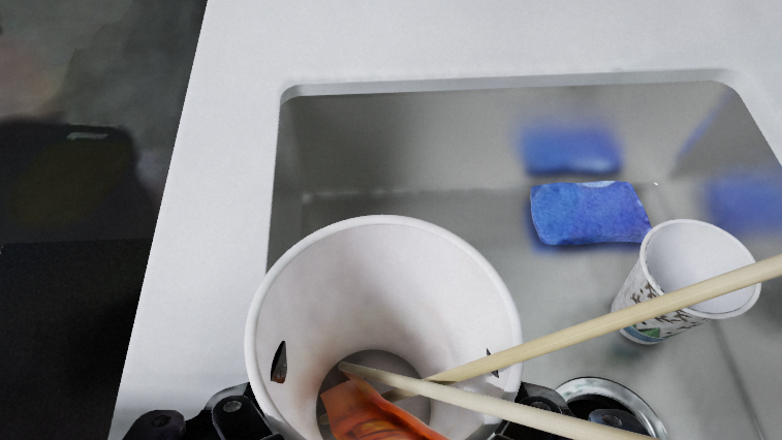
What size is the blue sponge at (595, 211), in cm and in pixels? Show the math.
Actual size ~ 12.2 cm
Edges: (532, 214), (645, 210)
Size in the image = sqrt((645 - 532)**2 + (214 - 210)**2) = 113 px
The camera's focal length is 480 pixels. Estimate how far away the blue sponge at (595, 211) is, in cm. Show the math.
Depth = focal length * actual size / size in the image = 480 * 12.2 / 113 = 51.8 cm
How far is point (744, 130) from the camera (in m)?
0.433
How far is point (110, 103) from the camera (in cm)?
163.8
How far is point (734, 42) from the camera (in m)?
0.440
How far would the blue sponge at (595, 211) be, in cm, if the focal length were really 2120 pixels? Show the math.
Depth = focal length * actual size / size in the image = 2120 * 12.2 / 113 = 228.9 cm
